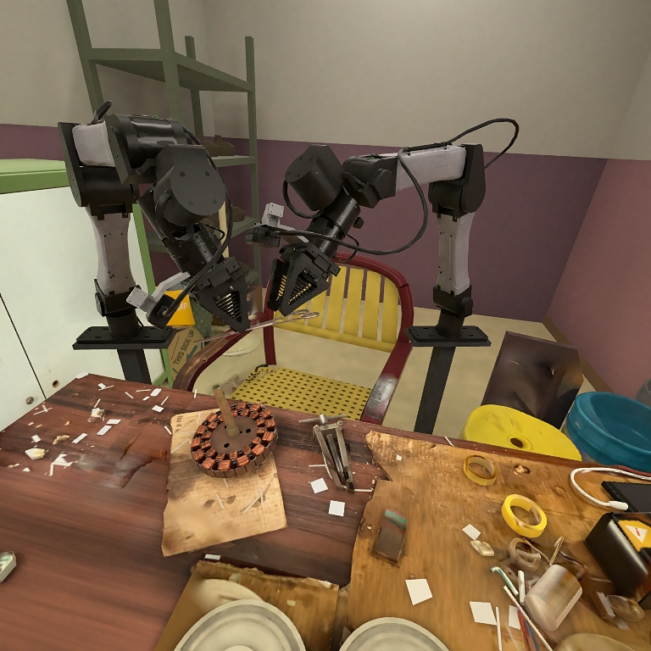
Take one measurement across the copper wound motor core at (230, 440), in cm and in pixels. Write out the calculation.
Physical size ≈ 13.7 cm
Edge pixels: (213, 477), (250, 402)
Size in pixels = √((250 - 213)² + (477 - 402)²) = 84 px
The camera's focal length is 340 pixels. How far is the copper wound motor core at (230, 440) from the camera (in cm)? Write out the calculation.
Depth = focal length · physical size / size in pixels = 340 · 13.7 / 84 = 55.5 cm
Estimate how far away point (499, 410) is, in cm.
112.8
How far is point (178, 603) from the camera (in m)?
0.36
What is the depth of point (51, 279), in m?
1.01
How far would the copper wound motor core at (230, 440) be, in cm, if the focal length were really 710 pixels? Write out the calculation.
Depth = focal length · physical size / size in pixels = 710 · 13.7 / 84 = 115.8 cm
